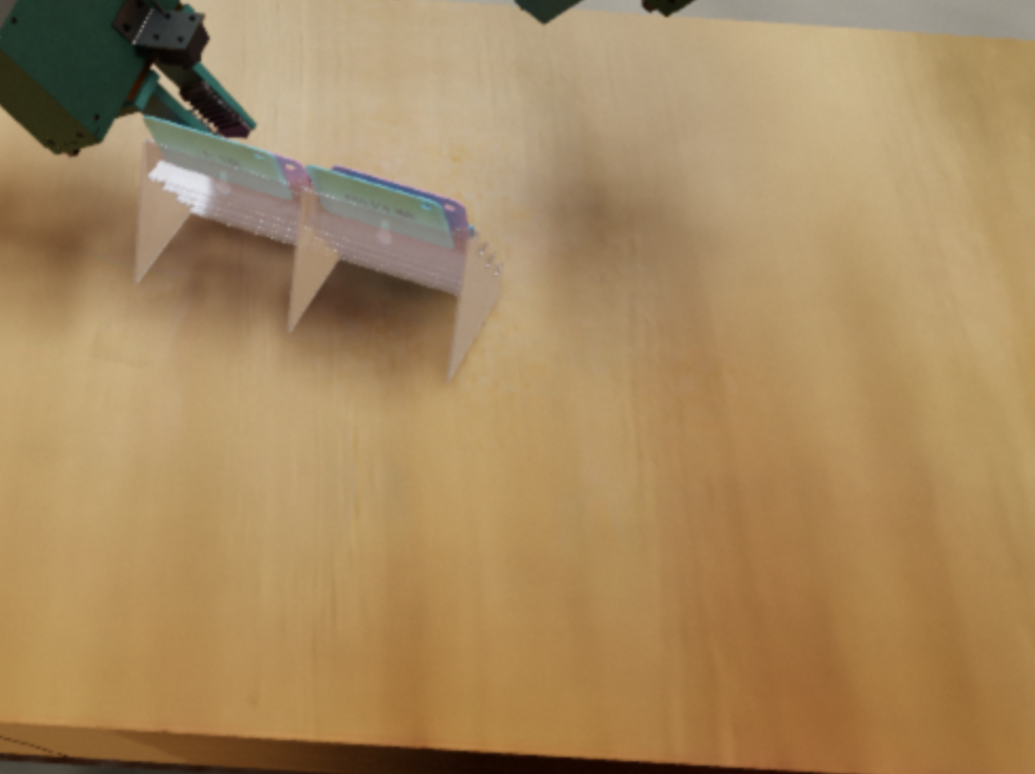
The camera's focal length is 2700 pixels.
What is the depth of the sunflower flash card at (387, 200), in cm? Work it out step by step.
Actual span: about 8.1 cm
Endpoints: (309, 176), (446, 218)
Span in the image = sqrt((446 - 309)^2 + (218 - 176)^2) = 143 px
Depth = focal length * actual span / span in the image = 2700 * 8.1 / 143 = 152.9 cm
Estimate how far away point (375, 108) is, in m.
1.779
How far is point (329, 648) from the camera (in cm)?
138.0
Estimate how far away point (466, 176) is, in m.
1.724
